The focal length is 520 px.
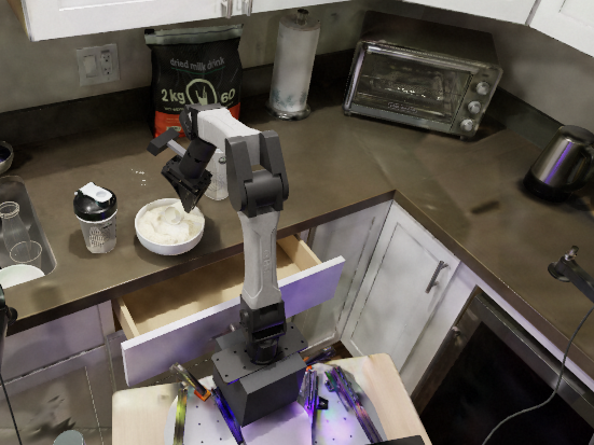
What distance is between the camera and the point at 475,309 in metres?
1.451

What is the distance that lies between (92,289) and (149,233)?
17.6 centimetres

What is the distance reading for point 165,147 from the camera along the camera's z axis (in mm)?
1135

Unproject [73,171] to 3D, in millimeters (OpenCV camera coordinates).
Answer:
(-621, -141, 1387)

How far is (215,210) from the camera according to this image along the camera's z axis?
53.59 inches

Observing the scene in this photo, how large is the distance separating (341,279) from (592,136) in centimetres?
84.5

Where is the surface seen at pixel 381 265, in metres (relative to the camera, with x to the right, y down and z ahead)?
(0.275, 0.142, 1.745)

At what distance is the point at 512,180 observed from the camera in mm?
1671

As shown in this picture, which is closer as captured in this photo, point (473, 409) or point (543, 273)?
point (543, 273)

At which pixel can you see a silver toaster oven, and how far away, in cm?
(430,67), 164.4 cm

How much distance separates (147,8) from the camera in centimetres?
108.7

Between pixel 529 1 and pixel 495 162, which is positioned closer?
pixel 529 1

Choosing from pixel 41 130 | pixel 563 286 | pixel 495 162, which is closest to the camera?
pixel 563 286

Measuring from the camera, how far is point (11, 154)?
132.3 cm

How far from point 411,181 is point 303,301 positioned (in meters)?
0.508

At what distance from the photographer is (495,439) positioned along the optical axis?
1541 mm

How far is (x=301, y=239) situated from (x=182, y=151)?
0.462m

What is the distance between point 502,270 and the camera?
4.473 feet
